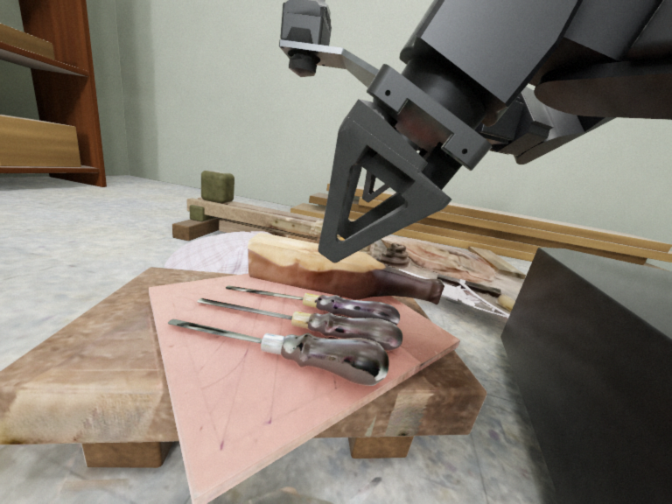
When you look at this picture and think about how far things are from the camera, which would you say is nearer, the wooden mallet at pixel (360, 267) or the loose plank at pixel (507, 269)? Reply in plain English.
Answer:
The wooden mallet is in front.
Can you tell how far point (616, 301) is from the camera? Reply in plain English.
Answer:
The depth is 28.4cm.
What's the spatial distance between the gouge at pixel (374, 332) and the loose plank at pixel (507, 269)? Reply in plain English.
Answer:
Around 113.5cm, point to point.
